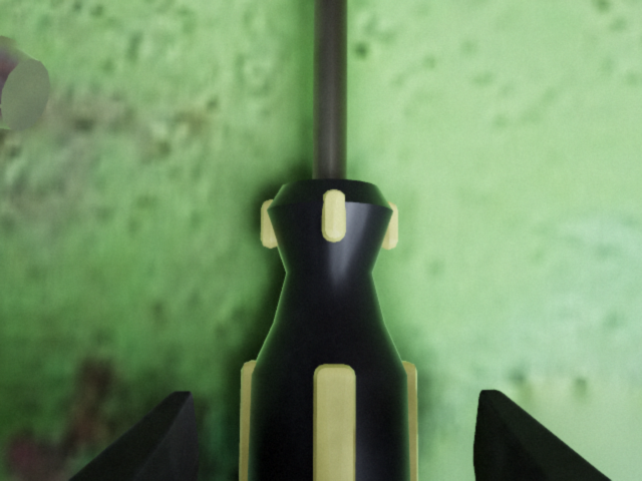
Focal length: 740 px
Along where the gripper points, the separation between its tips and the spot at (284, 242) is 1.4 cm.
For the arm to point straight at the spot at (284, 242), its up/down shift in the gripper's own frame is 2.5 cm up.
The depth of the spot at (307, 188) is 11.3 cm.
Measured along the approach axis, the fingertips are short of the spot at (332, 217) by 1.0 cm.
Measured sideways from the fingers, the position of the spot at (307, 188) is 0.4 cm to the left.
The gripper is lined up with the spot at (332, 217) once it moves 0.1 cm to the left and 3.1 cm up.
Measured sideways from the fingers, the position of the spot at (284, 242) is 0.8 cm to the left.
